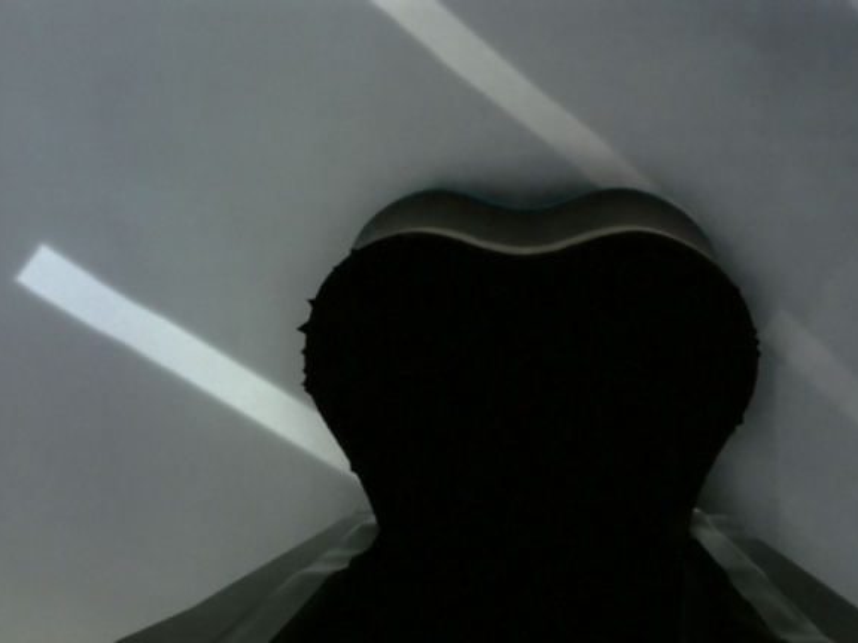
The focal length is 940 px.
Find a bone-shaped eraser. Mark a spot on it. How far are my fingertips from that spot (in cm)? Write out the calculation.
Where the fingertips would meet: at (539, 483), depth ≈ 9.9 cm
Bone-shaped eraser: at (574, 427), depth ≈ 8.3 cm
Forward = object depth − fingertip depth = 8.3 − 9.9 = -1.6 cm
Right of the fingertips ≈ 0.3 cm
Down from the fingertips ≈ -0.8 cm
Straight-line distance = √(forward² + right² + down²) = √((-1.6)² + 0.3² + (-0.8)²) = 1.8 cm
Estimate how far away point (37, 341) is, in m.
0.104
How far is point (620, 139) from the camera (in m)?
0.096
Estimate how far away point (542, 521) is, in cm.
8.5
